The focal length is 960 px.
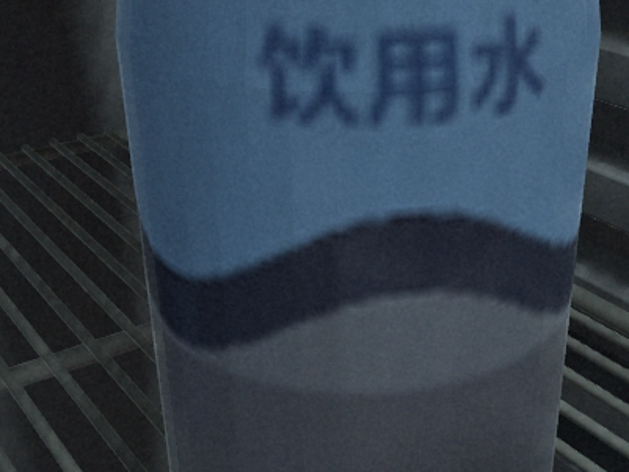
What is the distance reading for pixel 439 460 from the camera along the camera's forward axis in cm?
10.9

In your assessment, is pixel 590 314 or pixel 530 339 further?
pixel 590 314

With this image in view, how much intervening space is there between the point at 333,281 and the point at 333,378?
0.47 inches

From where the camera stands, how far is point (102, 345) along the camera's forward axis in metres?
0.23

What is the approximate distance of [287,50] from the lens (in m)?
0.09

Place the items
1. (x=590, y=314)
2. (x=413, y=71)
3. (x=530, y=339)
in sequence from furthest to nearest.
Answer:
(x=590, y=314) > (x=530, y=339) > (x=413, y=71)

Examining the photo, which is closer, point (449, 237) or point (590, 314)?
point (449, 237)

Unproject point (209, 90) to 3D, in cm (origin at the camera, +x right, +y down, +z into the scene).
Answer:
(-1.0, -1.4, 9.4)

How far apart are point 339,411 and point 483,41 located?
1.67 inches

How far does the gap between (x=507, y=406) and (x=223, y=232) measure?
0.04m

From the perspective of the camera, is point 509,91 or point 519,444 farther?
point 519,444

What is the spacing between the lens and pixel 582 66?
0.10 m

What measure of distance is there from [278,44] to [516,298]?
1.52 inches

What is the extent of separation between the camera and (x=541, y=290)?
0.11 m

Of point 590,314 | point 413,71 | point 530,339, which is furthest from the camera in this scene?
point 590,314

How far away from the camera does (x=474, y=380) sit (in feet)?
0.35

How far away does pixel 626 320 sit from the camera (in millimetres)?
225

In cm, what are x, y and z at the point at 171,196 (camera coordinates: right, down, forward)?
(-1.5, -0.4, 10.4)

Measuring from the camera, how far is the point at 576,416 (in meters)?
0.19

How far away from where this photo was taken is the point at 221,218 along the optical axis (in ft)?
0.33

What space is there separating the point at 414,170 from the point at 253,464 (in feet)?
0.14

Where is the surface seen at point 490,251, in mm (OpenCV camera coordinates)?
(18, 2, 99)
